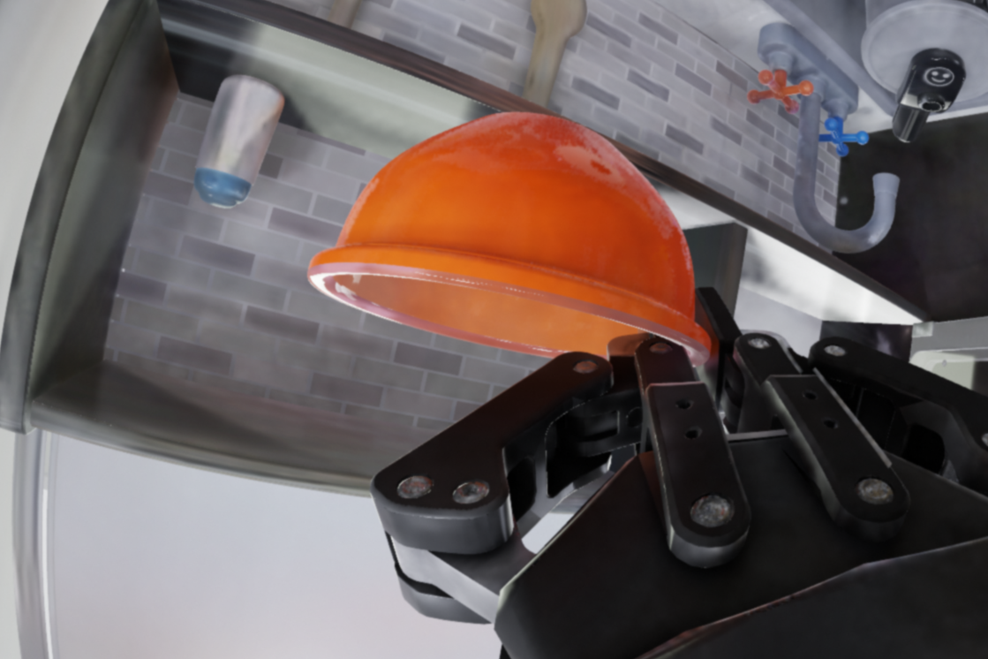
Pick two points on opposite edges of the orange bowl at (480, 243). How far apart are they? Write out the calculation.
Actual span ≈ 7.9 cm
Edge pixels: (357, 198), (692, 265)
Span in pixels = √((692 - 357)² + (265 - 198)²) = 342 px
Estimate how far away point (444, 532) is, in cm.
7.9
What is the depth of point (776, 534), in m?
0.07
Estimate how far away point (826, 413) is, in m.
0.09
